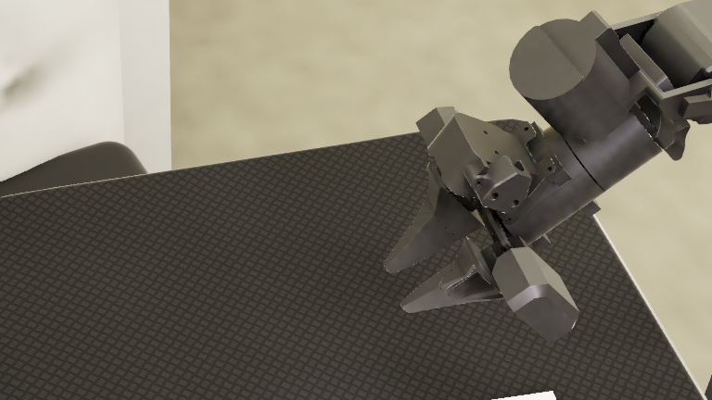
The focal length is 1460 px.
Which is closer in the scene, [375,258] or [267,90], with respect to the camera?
[375,258]

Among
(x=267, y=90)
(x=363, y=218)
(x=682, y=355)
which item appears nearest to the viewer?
(x=363, y=218)

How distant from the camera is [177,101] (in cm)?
261.8

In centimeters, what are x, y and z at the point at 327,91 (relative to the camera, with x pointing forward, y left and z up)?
(267.2, 5.2, 20.0)

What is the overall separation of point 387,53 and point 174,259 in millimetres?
1509

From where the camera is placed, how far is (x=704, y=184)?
2.56 metres

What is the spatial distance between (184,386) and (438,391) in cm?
21.3

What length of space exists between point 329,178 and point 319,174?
1.1 cm

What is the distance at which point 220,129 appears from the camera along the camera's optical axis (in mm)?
2573

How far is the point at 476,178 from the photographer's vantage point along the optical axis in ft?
2.96

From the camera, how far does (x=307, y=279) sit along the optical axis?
130.7 cm

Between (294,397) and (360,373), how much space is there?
0.204 ft

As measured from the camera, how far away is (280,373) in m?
1.23

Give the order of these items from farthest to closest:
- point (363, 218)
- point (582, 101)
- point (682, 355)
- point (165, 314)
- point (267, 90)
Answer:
point (267, 90), point (682, 355), point (363, 218), point (165, 314), point (582, 101)

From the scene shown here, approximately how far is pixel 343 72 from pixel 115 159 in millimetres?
640

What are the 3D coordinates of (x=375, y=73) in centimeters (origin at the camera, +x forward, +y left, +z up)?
(272.0, -3.6, 23.7)

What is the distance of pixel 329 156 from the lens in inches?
56.08

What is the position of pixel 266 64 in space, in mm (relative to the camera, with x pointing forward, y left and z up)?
(2715, 167, 253)

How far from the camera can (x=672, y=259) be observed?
2423 millimetres

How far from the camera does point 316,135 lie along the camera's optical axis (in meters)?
2.58

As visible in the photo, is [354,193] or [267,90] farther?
[267,90]

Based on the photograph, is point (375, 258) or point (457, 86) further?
point (457, 86)

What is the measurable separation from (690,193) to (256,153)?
0.76m
